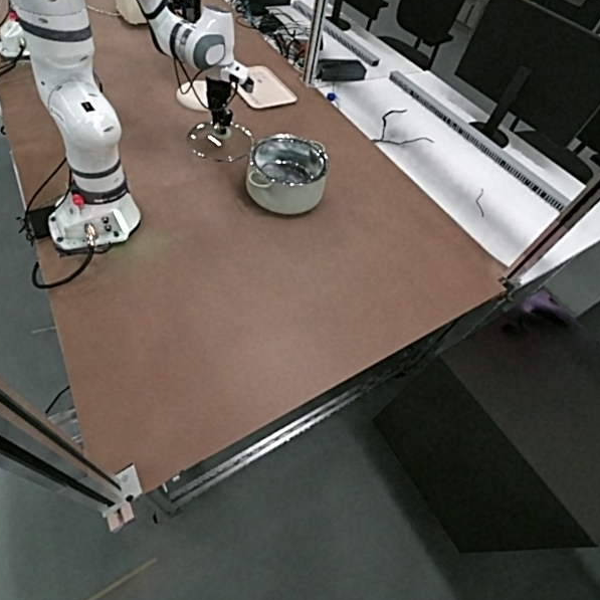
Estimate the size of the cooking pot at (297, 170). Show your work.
Actual size ≈ 23.8 cm
Edge pixels: (247, 165), (324, 182)
Size in pixels = sqrt((324 - 247)^2 + (182 - 165)^2) = 79 px
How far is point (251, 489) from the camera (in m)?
1.37
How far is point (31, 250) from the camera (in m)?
1.84
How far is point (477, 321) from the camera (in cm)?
154.5
